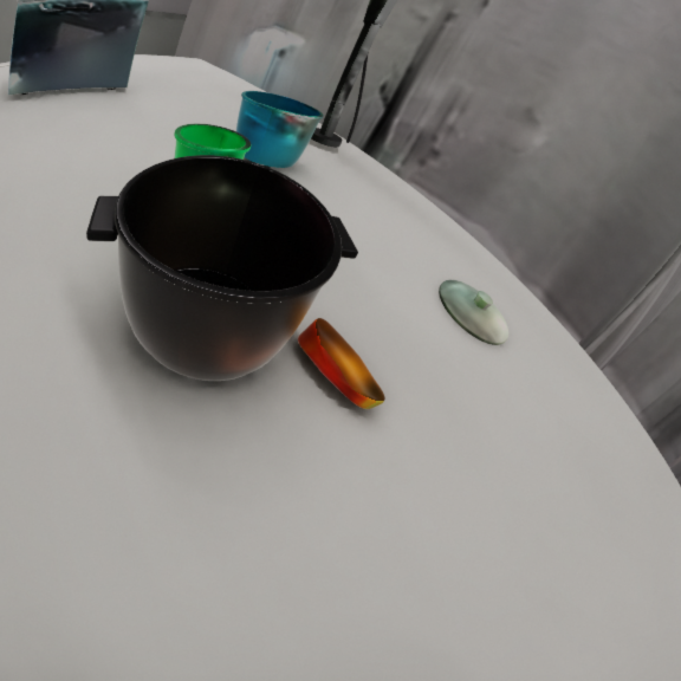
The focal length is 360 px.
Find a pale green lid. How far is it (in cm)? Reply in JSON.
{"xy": [479, 312], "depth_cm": 33.7}
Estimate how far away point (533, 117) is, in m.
0.46
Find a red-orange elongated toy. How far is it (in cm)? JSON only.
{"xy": [319, 344], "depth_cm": 21.6}
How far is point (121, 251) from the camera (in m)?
0.14
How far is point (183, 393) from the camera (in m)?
0.19
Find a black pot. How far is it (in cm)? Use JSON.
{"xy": [218, 248], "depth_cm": 24.5}
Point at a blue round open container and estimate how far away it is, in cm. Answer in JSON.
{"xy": [274, 118], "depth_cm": 36.6}
